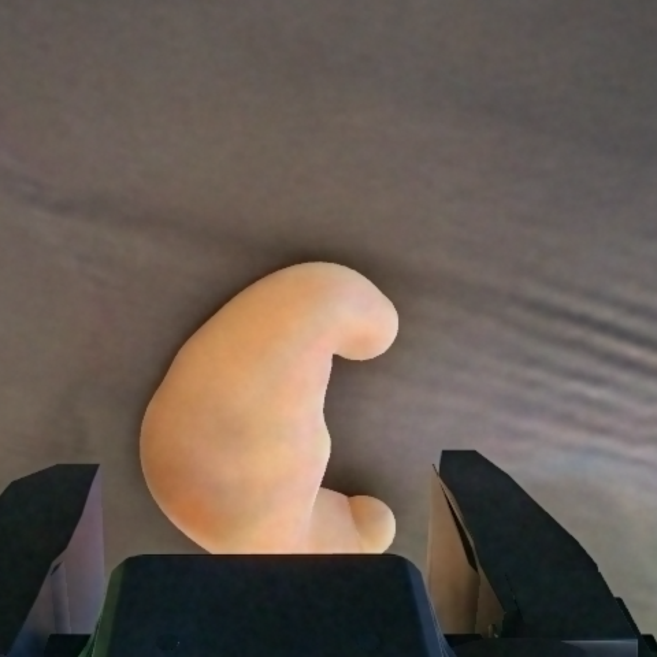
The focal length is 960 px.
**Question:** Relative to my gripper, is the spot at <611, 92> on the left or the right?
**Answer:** right

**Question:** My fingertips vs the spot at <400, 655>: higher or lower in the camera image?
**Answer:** higher

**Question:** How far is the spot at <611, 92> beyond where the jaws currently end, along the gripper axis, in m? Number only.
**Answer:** 0.030

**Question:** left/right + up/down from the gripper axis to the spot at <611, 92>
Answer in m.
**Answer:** 0.059 right, 0.062 up

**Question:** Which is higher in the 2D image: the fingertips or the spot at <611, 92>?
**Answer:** the spot at <611, 92>

